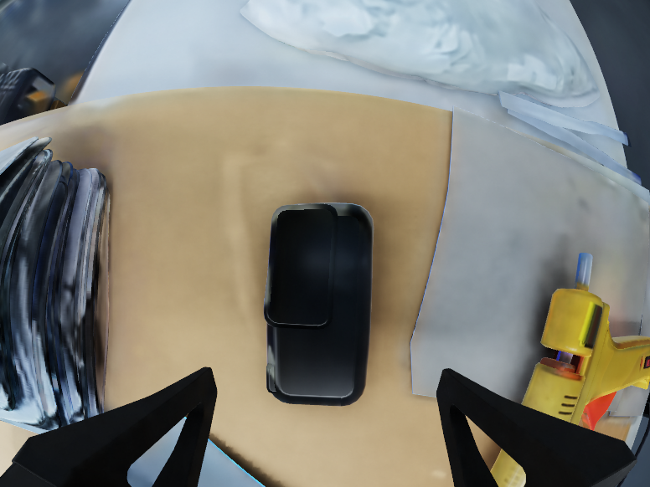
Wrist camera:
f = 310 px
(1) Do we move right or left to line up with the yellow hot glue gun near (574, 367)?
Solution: Confirmed: right.
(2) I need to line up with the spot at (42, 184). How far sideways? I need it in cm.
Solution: It's 18.3 cm left.
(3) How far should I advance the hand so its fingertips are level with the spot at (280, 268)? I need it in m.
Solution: About 0.055 m, forward only.
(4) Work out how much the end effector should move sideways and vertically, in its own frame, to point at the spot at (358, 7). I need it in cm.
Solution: Shift 2.6 cm right and 21.3 cm up.
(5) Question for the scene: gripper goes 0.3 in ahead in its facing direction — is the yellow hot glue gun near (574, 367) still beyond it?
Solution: yes
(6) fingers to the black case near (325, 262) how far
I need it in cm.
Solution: 6.4 cm from the fingertips.
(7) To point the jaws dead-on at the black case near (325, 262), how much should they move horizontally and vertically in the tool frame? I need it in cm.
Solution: Shift 0.1 cm left and 2.9 cm up.
